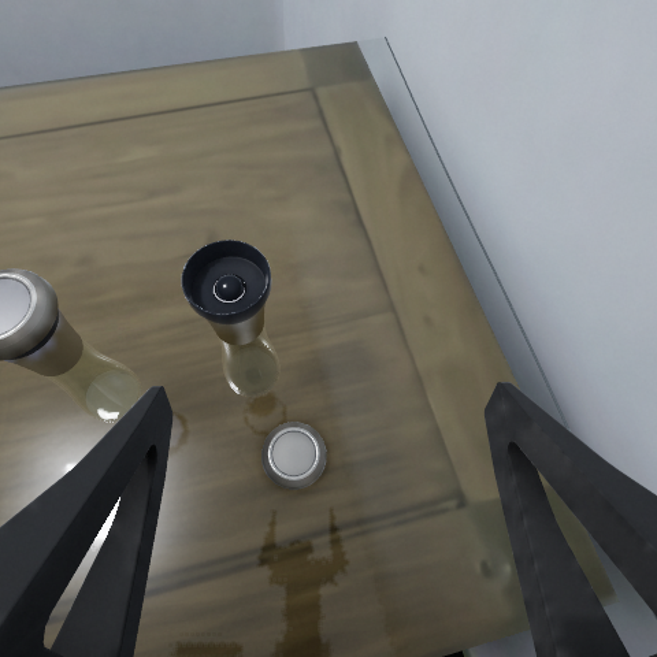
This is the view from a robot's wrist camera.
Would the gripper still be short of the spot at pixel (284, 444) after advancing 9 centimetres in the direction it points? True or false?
True.
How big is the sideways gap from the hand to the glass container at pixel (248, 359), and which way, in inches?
2.1 inches left, more or less.
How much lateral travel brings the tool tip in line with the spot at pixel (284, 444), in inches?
Roughly 1.0 inches left for the spot at pixel (284, 444).
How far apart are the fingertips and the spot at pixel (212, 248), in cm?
The fingertips are 20.9 centimetres from the spot at pixel (212, 248).
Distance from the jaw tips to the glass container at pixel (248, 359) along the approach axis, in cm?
17.7 centimetres in the pointing direction.
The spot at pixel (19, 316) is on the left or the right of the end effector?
It's left for the spot at pixel (19, 316).
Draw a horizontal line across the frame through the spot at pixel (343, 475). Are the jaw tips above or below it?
The jaw tips appear above the spot at pixel (343, 475) in the frame.
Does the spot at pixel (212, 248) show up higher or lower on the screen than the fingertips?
The spot at pixel (212, 248) is higher in the photo.
